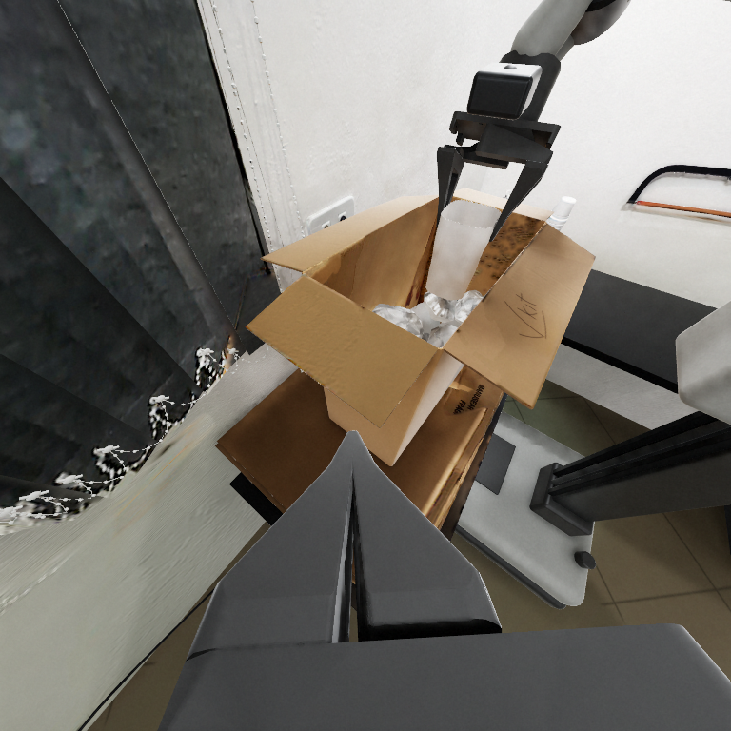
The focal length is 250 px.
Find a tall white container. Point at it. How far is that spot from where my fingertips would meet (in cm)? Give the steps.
Where the fingertips would meet: at (352, 442), depth ≈ 11.4 cm
Tall white container: at (445, 279), depth ≈ 34.6 cm
Forward = object depth − fingertip depth = 34.6 − 11.4 = 23.2 cm
Right of the fingertips ≈ 11.8 cm
Down from the fingertips ≈ -15.5 cm
Straight-line distance = √(forward² + right² + down²) = √(23.2² + 11.8² + (-15.5)²) = 30.3 cm
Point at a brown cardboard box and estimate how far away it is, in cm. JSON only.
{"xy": [356, 359], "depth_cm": 19.3}
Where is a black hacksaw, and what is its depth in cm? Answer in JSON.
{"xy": [721, 173], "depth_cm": 65.1}
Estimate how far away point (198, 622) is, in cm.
74.9
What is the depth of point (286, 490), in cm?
41.8
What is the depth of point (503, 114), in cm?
18.9
